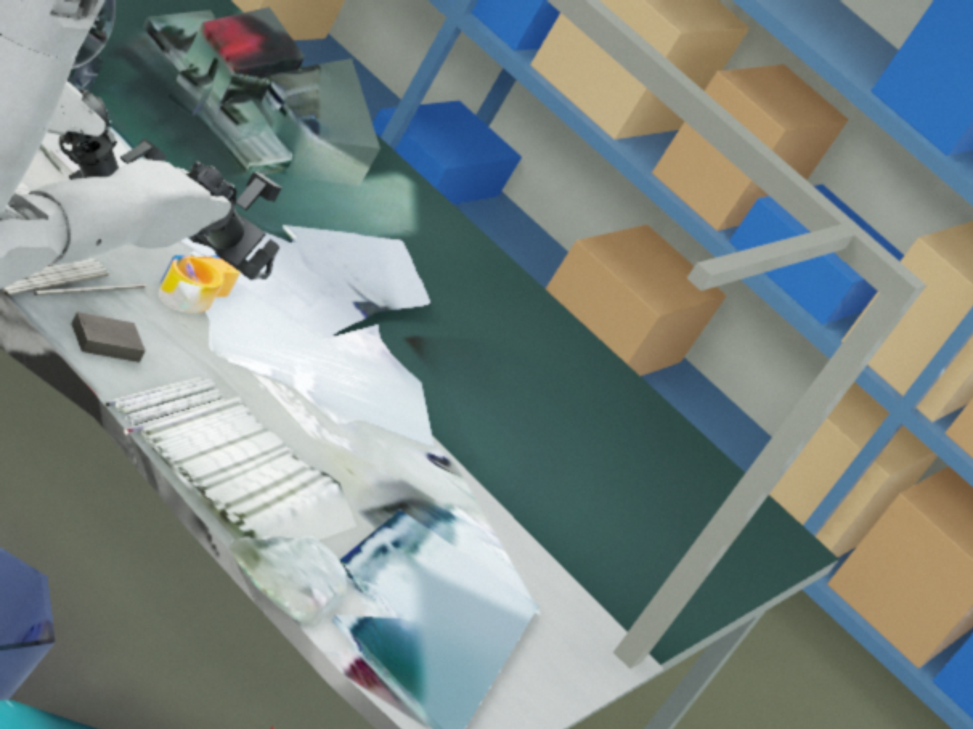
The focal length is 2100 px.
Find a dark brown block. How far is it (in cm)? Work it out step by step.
Location: (98, 339)
Edges: (74, 330), (142, 344)
Apparent size = √((142 - 74)² + (344 - 330)²) = 69 px
Actual size ≈ 10.6 cm
Distance = focal length × actual size / apparent size = 2100 × 10.6 / 69 = 322.6 cm
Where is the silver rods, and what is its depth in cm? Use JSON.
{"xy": [227, 439], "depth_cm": 323.6}
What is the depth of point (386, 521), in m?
3.31
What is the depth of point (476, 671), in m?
3.15
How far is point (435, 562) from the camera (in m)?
3.30
